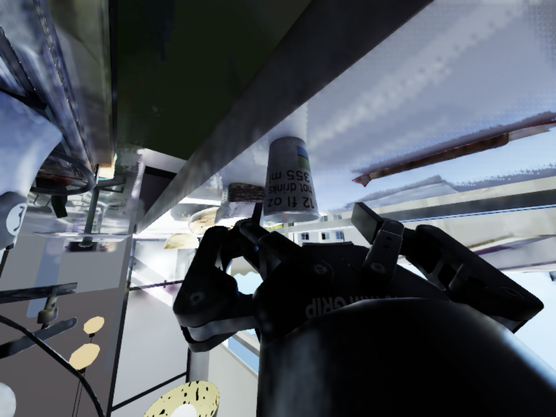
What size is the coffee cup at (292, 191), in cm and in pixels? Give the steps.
True size ≈ 13.4 cm
Endpoints: (292, 137), (292, 222)
Apparent size = 222 − 137 = 85 px
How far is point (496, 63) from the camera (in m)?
0.147
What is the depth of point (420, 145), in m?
0.268
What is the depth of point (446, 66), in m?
0.149
